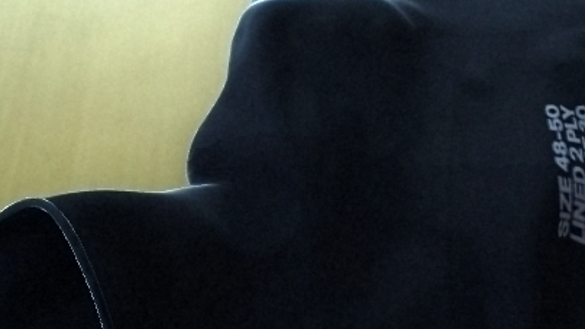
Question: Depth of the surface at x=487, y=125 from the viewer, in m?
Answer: about 0.270 meters

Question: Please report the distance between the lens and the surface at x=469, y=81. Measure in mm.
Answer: about 278 millimeters

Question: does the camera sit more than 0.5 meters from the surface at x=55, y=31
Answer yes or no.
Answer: no

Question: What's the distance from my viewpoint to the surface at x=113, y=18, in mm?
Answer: about 323 millimeters

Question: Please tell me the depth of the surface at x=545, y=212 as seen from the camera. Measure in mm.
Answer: about 249 millimeters

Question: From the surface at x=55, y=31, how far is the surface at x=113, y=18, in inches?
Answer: about 1.1 inches

